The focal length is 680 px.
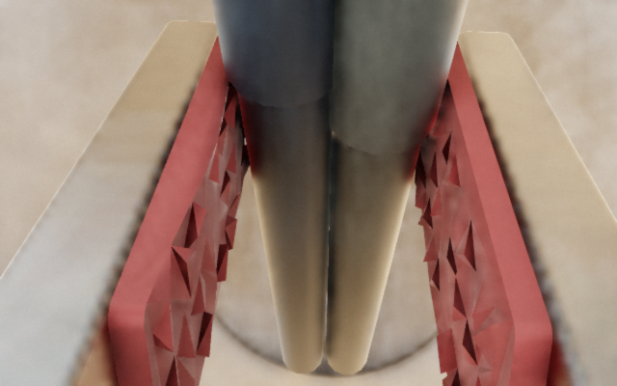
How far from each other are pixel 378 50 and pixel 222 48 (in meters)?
0.013

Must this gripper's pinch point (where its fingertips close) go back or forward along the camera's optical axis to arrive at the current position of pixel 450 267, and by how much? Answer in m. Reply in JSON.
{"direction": "back", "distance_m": 0.022}

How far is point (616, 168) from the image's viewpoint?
78 mm

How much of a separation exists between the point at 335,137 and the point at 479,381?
3.2cm

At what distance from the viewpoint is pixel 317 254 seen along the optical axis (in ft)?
0.291

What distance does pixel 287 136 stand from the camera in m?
0.063

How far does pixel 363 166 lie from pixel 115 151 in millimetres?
26

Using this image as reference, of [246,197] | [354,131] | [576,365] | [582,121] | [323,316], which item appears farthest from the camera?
[246,197]

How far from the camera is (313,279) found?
3.74 inches

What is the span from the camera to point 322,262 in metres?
0.093

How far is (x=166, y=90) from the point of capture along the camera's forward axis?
2.20 inches

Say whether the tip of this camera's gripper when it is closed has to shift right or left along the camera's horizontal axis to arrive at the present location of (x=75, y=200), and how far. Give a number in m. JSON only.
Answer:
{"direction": "left", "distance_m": 0.018}

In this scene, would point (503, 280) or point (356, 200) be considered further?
point (356, 200)

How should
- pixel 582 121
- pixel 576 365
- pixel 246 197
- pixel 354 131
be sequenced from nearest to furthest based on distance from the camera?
pixel 576 365 < pixel 354 131 < pixel 582 121 < pixel 246 197

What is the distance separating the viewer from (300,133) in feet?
0.205

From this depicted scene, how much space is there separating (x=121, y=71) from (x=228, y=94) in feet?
0.140

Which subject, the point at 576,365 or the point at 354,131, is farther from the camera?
the point at 354,131

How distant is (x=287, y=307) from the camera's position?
0.341 ft

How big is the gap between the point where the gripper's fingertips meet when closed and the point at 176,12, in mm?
33

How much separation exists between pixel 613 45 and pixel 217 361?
0.107m

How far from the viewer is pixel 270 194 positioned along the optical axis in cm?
7.3

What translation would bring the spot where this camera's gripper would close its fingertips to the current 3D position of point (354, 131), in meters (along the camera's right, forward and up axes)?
(0.001, -0.012, -0.004)

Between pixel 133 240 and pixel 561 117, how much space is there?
0.214 feet

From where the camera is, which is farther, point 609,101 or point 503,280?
point 609,101

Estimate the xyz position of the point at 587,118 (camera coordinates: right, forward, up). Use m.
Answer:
(0.033, 0.081, 0.009)

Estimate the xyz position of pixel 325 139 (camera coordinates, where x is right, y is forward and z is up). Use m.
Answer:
(0.002, 0.066, 0.005)

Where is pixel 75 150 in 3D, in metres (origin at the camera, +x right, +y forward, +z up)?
(-0.034, 0.099, 0.006)
